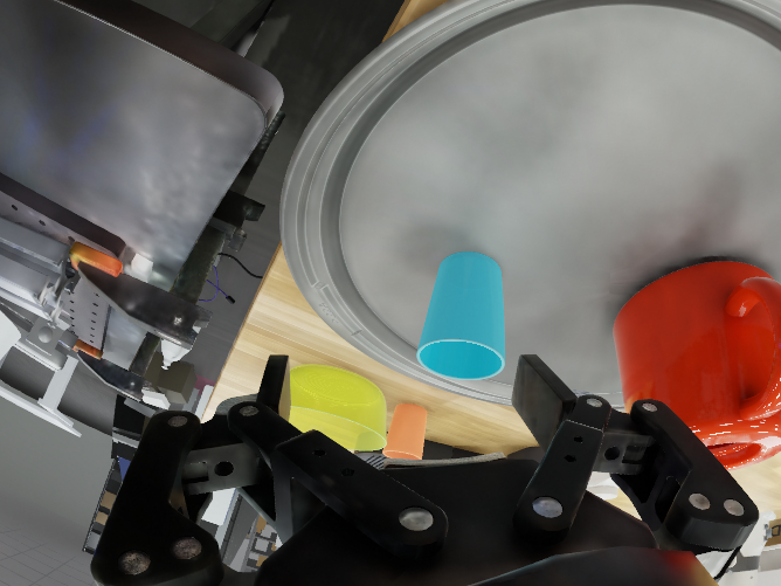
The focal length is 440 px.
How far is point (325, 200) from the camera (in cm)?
19.9
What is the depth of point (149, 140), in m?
0.192
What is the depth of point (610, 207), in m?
0.160
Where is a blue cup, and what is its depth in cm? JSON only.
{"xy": [478, 304], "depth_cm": 19.0}
